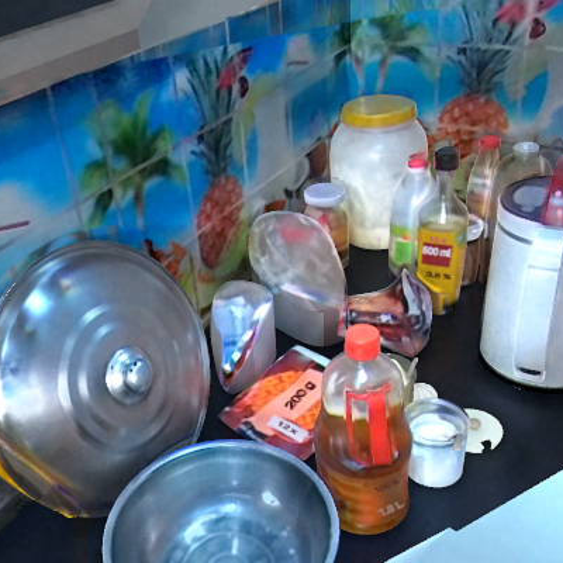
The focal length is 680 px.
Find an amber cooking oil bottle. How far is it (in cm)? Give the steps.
Location: (379, 465)
Edges: (314, 443), (412, 443)
Apparent size = 412 − 314 = 98 px
Physical size ≈ 10.5 cm
Distance = focal length × physical size / apparent size = 680 × 10.5 / 98 = 72.9 cm
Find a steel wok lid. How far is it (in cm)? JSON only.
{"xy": [75, 351], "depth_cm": 76.3}
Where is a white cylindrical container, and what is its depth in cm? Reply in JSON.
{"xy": [548, 294], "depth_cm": 77.5}
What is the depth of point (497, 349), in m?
0.944
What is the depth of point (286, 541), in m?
0.768
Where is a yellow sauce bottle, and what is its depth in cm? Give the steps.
Location: (451, 213)
Edges: (415, 240), (467, 244)
Apparent size = √((467 − 415)² + (244 − 240)²) = 52 px
Physical size ≈ 7.8 cm
Distance = focal length × physical size / apparent size = 680 × 7.8 / 52 = 102.0 cm
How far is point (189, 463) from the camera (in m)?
0.802
